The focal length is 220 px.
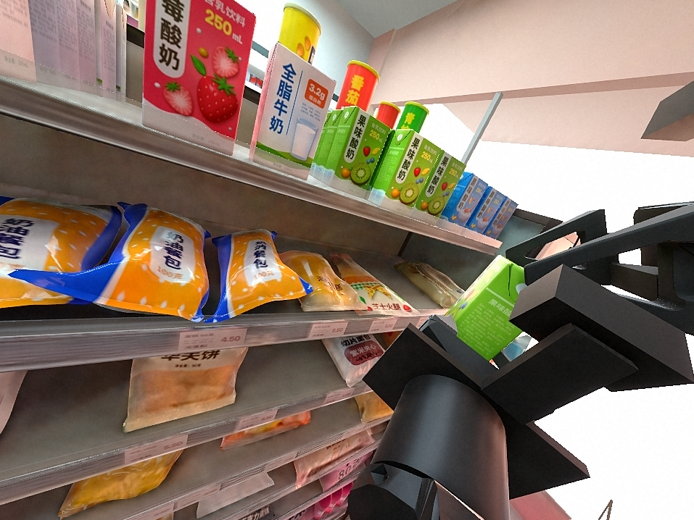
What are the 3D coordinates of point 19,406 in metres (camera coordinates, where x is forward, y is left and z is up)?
(0.248, 0.369, -0.165)

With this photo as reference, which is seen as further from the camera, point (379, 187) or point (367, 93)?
point (367, 93)

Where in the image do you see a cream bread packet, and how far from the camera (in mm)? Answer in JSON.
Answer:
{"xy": [162, 238], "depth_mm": 230}

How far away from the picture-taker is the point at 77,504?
0.297m

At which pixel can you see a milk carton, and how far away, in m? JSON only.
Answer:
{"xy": [278, 130], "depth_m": 0.226}

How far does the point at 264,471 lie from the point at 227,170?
0.541 metres

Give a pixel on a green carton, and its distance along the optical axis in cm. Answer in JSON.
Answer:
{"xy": [331, 131], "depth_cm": 33.4}

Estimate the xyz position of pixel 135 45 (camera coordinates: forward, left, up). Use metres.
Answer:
(0.312, 0.302, 0.308)

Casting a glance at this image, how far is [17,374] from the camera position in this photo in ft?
0.787

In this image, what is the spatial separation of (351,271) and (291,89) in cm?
31.5

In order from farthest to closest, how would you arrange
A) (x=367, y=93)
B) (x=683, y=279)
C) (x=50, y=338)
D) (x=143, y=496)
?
1. (x=367, y=93)
2. (x=143, y=496)
3. (x=50, y=338)
4. (x=683, y=279)

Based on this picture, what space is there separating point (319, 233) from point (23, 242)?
0.466 metres

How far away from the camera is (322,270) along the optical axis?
0.352 meters

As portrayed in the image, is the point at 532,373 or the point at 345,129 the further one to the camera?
the point at 345,129

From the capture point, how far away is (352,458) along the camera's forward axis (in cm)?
64.3

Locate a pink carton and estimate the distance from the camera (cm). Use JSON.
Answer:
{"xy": [210, 24], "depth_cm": 16.1}

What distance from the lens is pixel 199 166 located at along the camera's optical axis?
19.6cm

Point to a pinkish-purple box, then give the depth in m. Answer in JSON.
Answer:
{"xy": [64, 1], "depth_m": 0.184}

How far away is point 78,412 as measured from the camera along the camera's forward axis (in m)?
0.260

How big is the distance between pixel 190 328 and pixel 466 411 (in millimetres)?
235

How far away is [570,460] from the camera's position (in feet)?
0.336

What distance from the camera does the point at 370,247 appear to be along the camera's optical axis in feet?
2.341
